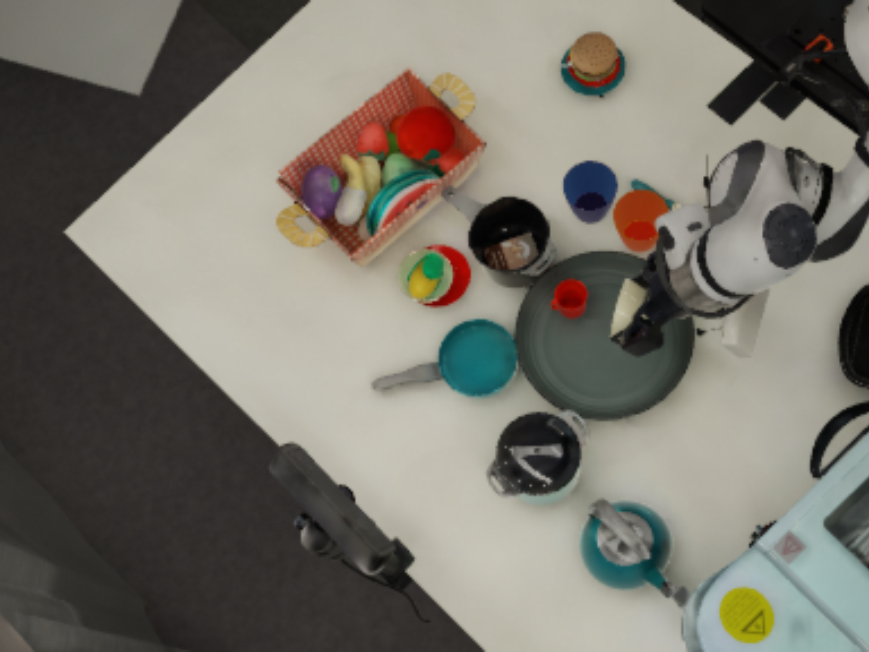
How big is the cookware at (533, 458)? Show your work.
Physical size ≈ 11.2 cm
Opposite edges: (508, 484), (567, 424)
Size in the image = √((567 - 508)² + (484 - 424)²) = 84 px
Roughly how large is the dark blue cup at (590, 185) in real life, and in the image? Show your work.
Physical size ≈ 9.0 cm
Opposite edges: (590, 161), (590, 224)
Size in the image = 224 - 161 = 63 px
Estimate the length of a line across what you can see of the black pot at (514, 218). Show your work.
Physical size ≈ 11.5 cm
Opposite edges: (468, 248), (536, 206)
Size in the image = √((536 - 468)² + (248 - 206)²) = 80 px
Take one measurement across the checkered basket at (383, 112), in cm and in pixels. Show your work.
Physical size ≈ 33.8 cm
Opposite edges: (292, 242), (475, 95)
Size in the image = √((475 - 292)² + (242 - 95)²) = 235 px
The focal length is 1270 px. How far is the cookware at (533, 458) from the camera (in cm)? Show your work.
Distance from the camera = focal length · physical size / size in the image = 1270 · 11.2 / 84 = 169.3 cm
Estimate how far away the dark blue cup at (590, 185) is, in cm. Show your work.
Distance from the camera = focal length · physical size / size in the image = 1270 · 9.0 / 63 = 181.4 cm
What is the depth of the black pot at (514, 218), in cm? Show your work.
Distance from the camera = focal length · physical size / size in the image = 1270 · 11.5 / 80 = 182.6 cm
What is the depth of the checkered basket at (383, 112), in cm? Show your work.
Distance from the camera = focal length · physical size / size in the image = 1270 · 33.8 / 235 = 182.7 cm
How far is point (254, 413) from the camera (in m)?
1.83
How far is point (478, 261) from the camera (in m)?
1.78
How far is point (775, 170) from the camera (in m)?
1.41
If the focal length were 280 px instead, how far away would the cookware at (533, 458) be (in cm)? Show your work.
Distance from the camera = focal length · physical size / size in the image = 280 · 11.2 / 84 = 37.3 cm
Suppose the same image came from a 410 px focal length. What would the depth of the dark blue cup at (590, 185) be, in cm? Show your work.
Distance from the camera = focal length · physical size / size in the image = 410 · 9.0 / 63 = 58.6 cm
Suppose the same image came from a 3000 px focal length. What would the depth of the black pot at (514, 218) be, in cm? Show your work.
Distance from the camera = focal length · physical size / size in the image = 3000 · 11.5 / 80 = 431.2 cm
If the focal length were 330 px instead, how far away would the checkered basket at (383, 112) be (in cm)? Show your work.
Distance from the camera = focal length · physical size / size in the image = 330 · 33.8 / 235 = 47.5 cm
